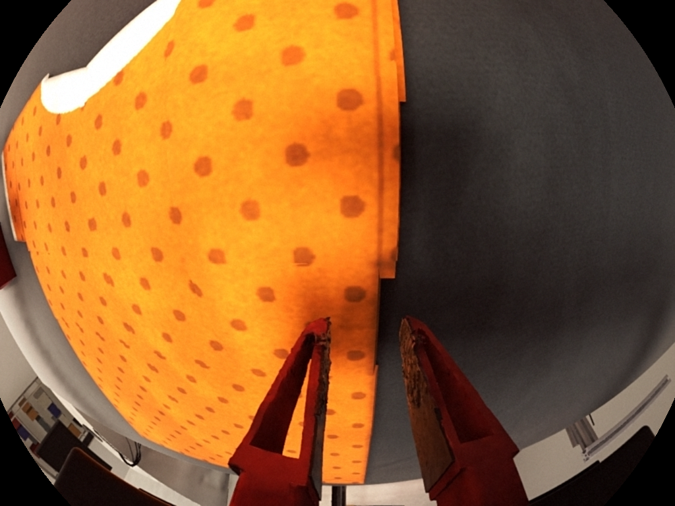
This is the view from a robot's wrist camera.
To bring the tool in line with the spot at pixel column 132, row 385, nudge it left.
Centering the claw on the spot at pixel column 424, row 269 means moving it 24 mm right and 22 mm up.
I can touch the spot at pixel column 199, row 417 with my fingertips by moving 124 mm left, 115 mm down and 10 mm forward.
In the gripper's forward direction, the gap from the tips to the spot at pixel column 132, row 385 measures 10 mm.
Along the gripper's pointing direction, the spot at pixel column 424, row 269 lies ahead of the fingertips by 14 mm.
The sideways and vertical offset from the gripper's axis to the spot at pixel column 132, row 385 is 195 mm left and 100 mm down.
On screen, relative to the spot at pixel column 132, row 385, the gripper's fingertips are higher.
